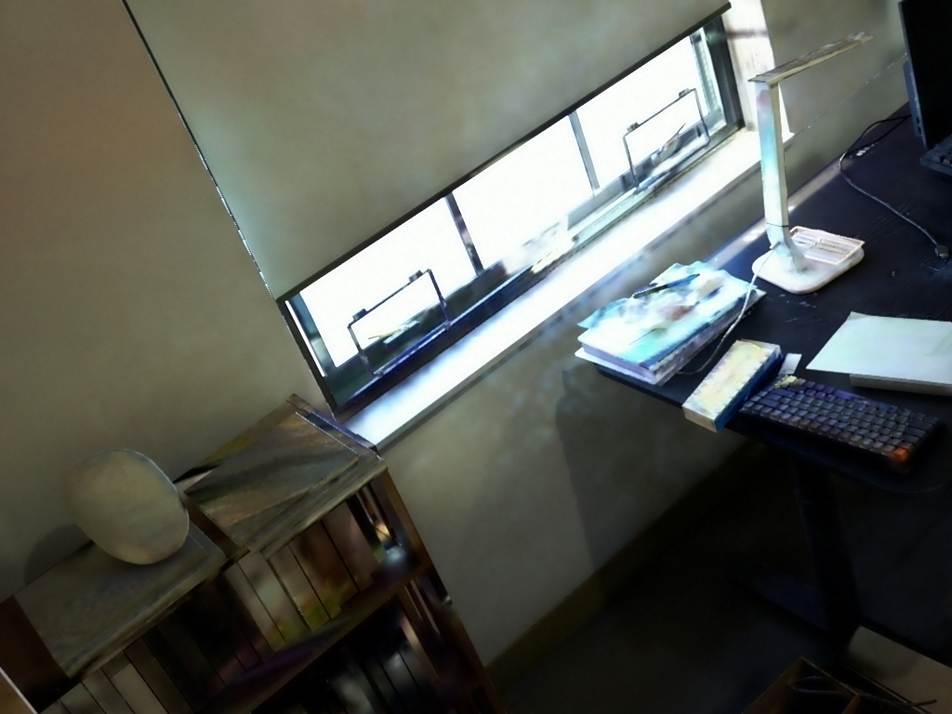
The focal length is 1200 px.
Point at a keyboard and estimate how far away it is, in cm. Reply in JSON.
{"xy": [846, 416], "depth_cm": 197.4}
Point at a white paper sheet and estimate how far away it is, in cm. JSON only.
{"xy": [920, 342], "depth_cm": 207.3}
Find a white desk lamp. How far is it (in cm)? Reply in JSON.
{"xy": [804, 278], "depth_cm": 235.3}
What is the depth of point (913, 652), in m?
2.237
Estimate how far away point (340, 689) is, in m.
2.128
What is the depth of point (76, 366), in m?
1.942
